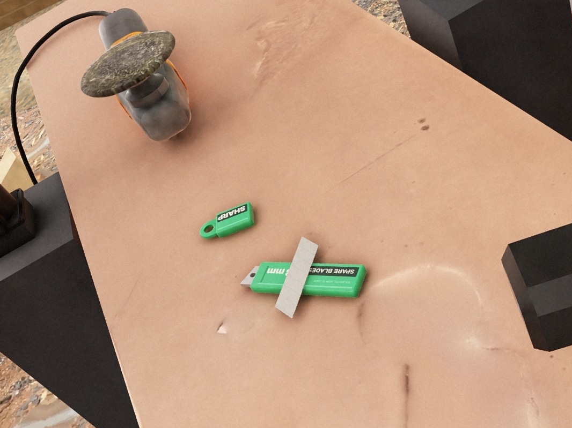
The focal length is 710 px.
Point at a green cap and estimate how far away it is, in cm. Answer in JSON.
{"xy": [225, 224], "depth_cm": 61.4}
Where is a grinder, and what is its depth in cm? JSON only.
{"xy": [156, 112], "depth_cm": 70.2}
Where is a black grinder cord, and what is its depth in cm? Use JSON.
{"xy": [57, 27], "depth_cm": 108.3}
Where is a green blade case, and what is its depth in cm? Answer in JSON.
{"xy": [319, 281], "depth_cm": 52.8}
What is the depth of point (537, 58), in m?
0.804
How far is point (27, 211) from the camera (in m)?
0.754
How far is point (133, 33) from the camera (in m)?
0.838
